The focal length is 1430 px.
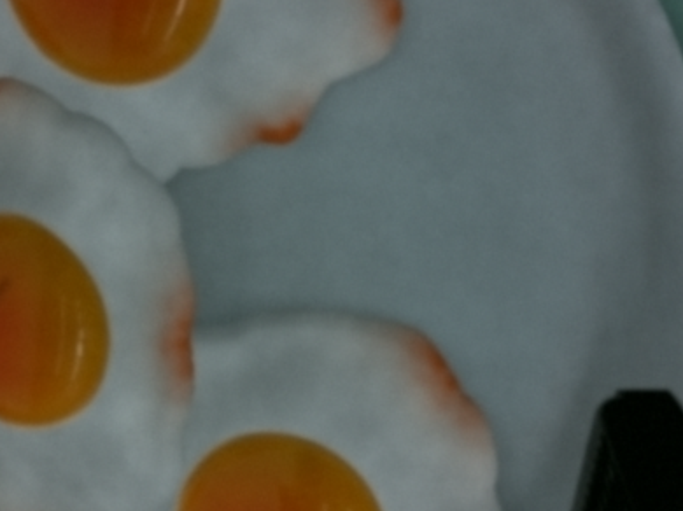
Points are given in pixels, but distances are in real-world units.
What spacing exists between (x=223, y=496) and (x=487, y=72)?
80 millimetres

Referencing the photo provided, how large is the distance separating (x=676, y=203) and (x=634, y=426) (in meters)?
0.097

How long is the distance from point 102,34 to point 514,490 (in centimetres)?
9.8

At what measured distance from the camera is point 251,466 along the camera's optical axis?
0.231 m

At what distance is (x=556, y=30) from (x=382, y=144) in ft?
0.107

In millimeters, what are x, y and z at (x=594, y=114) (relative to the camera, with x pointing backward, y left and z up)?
(-213, -37, 20)

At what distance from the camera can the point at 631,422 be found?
11.3cm

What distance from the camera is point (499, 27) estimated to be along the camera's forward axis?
0.216 meters

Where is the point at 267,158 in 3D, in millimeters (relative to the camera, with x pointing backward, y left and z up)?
(-233, 12, 16)

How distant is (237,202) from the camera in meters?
0.237

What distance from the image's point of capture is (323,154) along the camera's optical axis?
0.755 feet

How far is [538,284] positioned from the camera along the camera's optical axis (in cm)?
22.4

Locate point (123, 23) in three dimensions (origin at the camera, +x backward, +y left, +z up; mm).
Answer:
(-217, 33, 35)

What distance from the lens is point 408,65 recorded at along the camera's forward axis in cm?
22.2

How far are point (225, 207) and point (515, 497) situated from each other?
0.221ft

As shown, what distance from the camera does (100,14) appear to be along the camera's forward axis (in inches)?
8.53

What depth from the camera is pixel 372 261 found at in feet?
0.760

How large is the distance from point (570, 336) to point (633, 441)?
0.373ft
